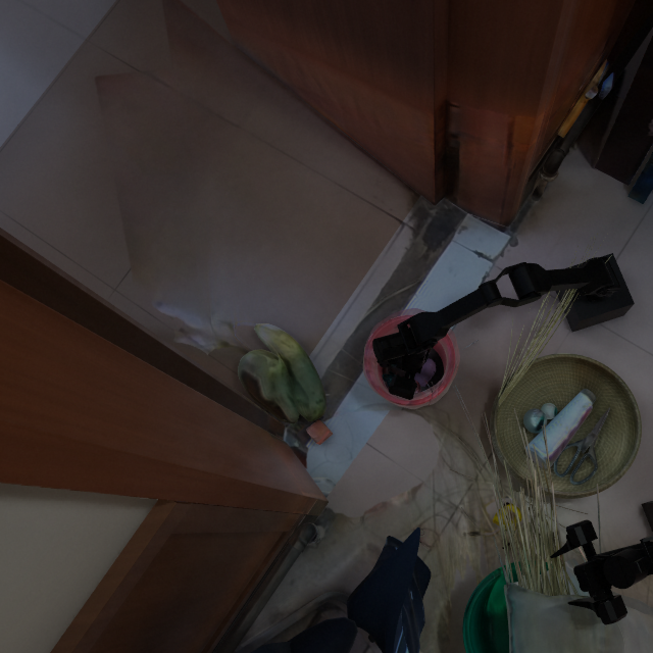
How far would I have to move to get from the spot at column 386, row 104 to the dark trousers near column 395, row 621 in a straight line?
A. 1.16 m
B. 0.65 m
A
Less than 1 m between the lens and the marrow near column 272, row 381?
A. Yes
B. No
B
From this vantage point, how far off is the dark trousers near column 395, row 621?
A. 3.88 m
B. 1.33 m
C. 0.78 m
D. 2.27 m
B
